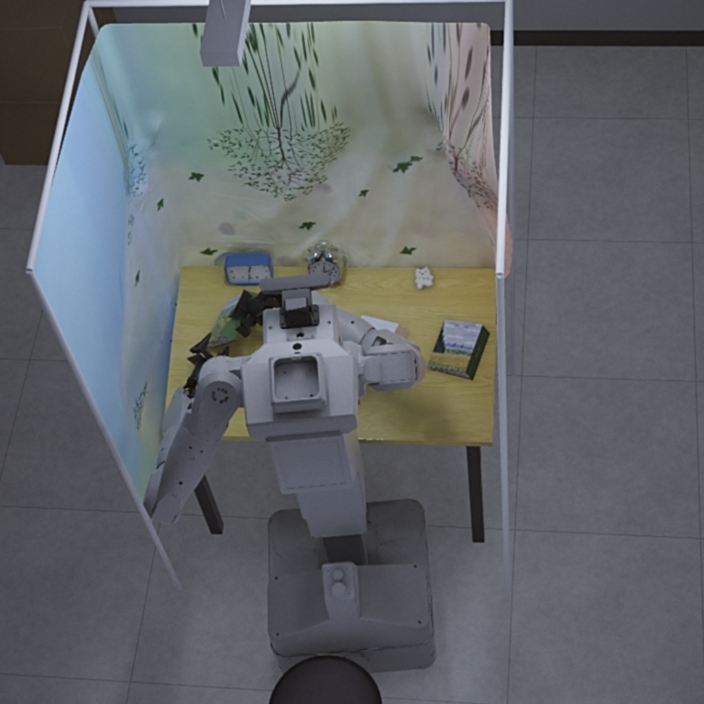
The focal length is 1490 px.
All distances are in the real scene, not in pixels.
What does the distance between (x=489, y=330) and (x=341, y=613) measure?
0.951 meters

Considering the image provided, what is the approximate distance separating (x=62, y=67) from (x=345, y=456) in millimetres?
2534

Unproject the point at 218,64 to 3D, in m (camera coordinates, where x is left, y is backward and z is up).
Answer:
(0.277, -3.101, 0.597)

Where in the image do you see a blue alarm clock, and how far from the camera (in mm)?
(251, 269), 4606 mm

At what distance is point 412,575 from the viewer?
447.7cm

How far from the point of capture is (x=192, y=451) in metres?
3.817

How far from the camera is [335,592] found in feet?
13.663

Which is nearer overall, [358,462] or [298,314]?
[298,314]

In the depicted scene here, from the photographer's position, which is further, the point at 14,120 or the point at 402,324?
the point at 14,120

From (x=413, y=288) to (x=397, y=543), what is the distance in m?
0.801

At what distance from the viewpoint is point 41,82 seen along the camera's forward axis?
559.8cm

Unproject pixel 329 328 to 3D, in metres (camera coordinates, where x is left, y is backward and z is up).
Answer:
(0.056, -3.699, 0.058)

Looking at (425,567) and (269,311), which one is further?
(425,567)

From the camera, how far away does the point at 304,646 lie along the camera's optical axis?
4.465m

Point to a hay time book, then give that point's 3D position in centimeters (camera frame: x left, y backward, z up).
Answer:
(460, 360), at (-32.0, -439.6, -2.6)

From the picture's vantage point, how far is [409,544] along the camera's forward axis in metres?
4.676

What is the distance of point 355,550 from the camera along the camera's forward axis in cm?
449.4

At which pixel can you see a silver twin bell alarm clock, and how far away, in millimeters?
(324,261), 4553 millimeters

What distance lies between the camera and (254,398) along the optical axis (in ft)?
11.569

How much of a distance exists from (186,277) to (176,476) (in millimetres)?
1013
